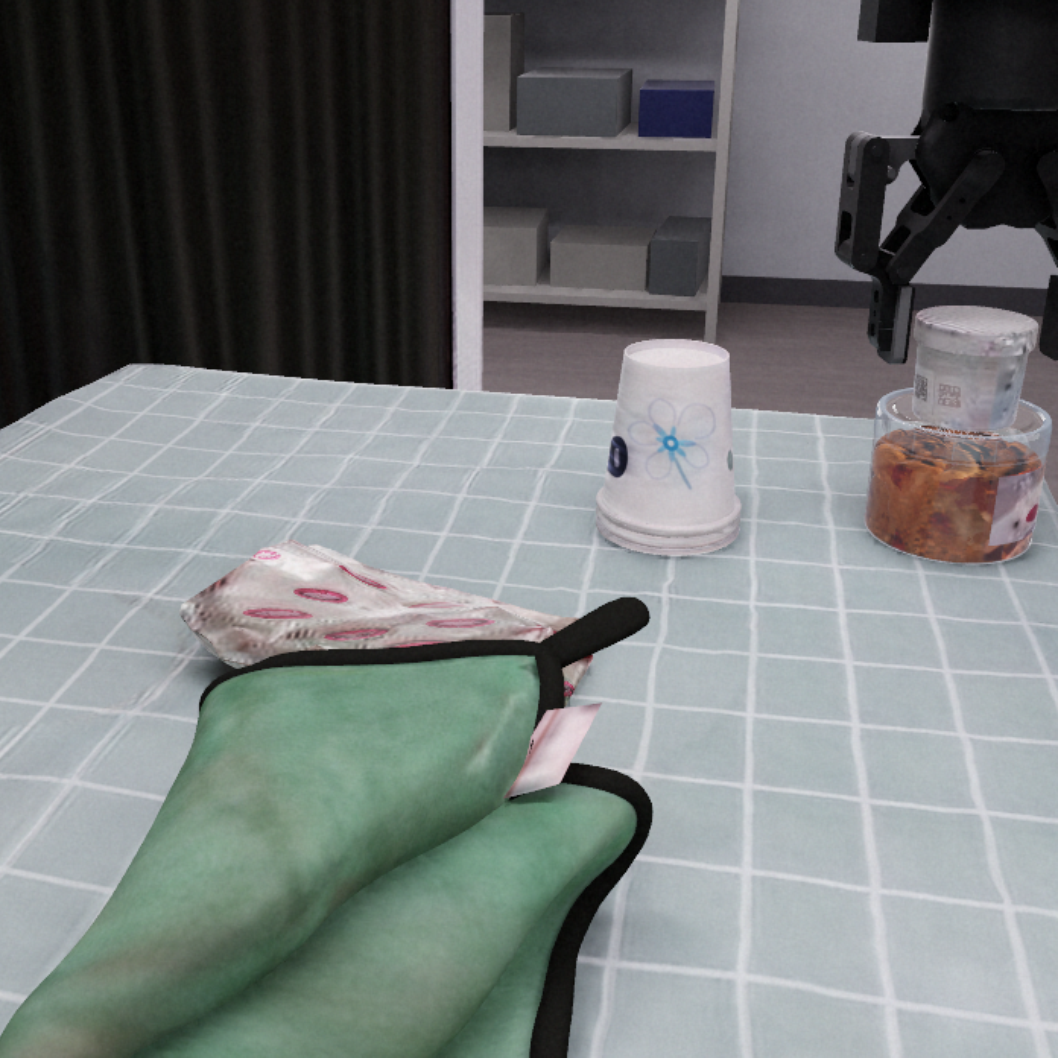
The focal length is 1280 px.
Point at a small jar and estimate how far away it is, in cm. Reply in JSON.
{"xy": [944, 377], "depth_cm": 59.9}
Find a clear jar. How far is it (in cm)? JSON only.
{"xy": [900, 511], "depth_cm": 62.6}
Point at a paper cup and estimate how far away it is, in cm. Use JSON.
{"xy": [719, 534], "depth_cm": 63.4}
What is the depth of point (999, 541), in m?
0.61
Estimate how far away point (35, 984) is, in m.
0.37
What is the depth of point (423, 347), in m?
1.16
